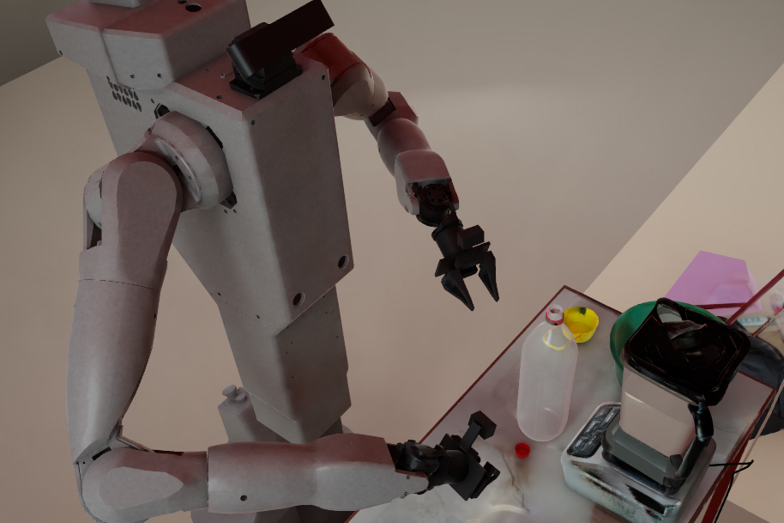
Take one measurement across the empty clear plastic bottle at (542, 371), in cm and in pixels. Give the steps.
True size ≈ 10.0 cm
Endpoints: (519, 368), (573, 376)
Size in pixels = sqrt((573 - 519)^2 + (376 - 368)^2) = 55 px
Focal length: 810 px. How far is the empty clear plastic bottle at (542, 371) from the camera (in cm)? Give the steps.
Depth = focal length * true size / size in pixels = 810 * 10.0 / 55 = 147.3 cm
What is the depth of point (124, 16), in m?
1.169
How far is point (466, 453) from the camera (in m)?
1.385
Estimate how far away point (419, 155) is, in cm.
159.7
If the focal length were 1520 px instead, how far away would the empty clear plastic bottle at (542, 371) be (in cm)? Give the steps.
Depth = focal length * true size / size in pixels = 1520 * 10.0 / 55 = 276.4 cm
